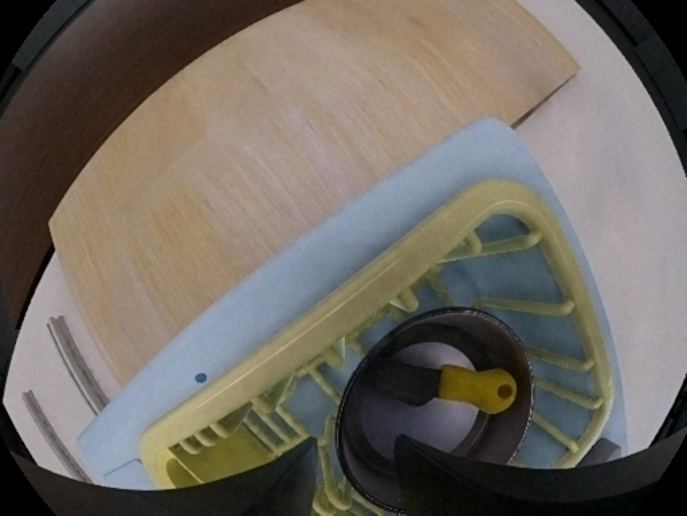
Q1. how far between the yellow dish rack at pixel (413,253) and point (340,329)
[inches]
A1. 1.1 in

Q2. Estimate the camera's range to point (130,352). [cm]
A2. 15.4 cm

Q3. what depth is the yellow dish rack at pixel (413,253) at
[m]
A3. 0.066 m

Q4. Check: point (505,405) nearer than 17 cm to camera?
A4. yes

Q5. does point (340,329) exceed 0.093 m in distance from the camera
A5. no

